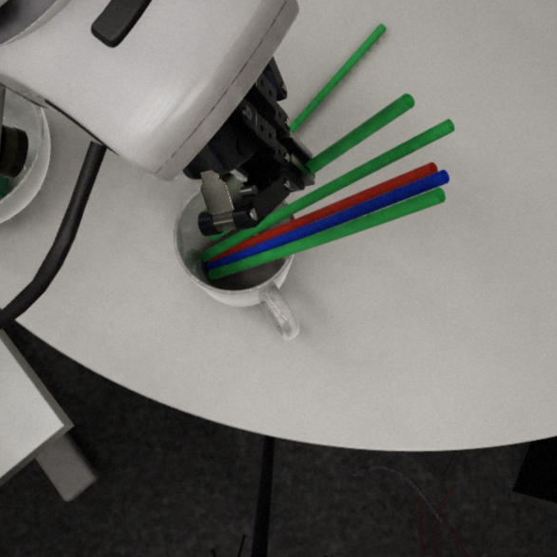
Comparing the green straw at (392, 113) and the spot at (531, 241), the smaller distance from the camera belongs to the green straw at (392, 113).
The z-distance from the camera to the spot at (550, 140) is 0.563 m.
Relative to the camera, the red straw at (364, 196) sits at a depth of 0.374 m.
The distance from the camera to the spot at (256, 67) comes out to 0.159 m.
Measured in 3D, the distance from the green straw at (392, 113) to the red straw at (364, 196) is 0.090 m.
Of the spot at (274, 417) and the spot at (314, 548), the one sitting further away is the spot at (314, 548).
